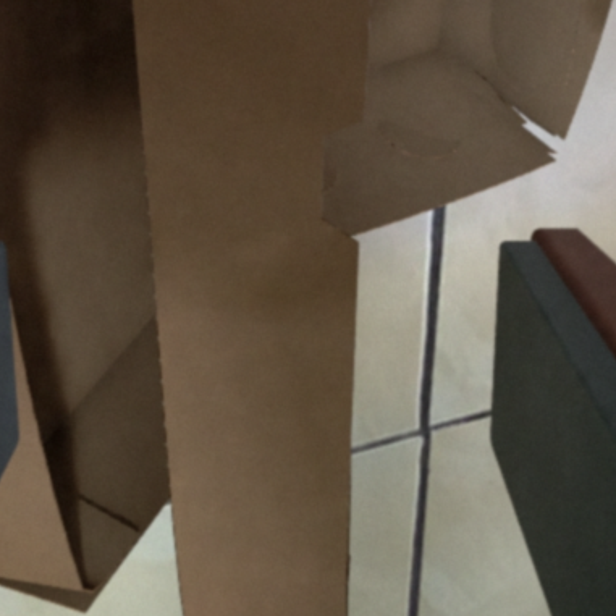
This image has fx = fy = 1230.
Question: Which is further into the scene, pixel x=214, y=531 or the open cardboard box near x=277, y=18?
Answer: pixel x=214, y=531

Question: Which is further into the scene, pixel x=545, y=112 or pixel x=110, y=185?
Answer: pixel x=545, y=112

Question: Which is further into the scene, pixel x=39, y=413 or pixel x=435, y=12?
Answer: pixel x=435, y=12

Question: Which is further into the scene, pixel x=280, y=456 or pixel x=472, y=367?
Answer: pixel x=472, y=367

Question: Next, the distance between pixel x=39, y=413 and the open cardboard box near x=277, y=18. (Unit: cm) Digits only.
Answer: 12

